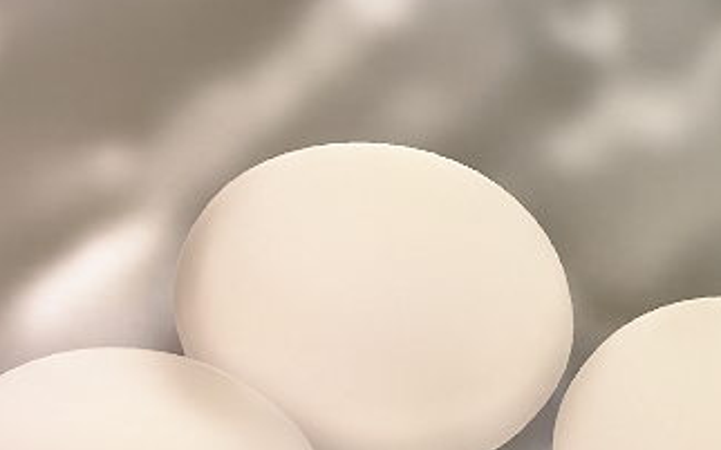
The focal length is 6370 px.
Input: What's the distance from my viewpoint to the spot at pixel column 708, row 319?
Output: Around 576 mm.
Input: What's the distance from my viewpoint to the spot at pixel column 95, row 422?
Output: Around 554 mm.
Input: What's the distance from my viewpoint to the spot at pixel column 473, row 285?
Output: Around 574 mm.
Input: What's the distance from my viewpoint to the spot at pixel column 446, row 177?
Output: Around 585 mm.
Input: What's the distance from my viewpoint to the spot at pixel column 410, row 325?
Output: Around 569 mm.
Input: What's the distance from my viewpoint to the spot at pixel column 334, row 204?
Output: Around 580 mm.
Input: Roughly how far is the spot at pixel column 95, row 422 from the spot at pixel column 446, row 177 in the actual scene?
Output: Roughly 49 mm.
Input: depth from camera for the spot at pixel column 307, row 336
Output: About 566 mm from the camera.
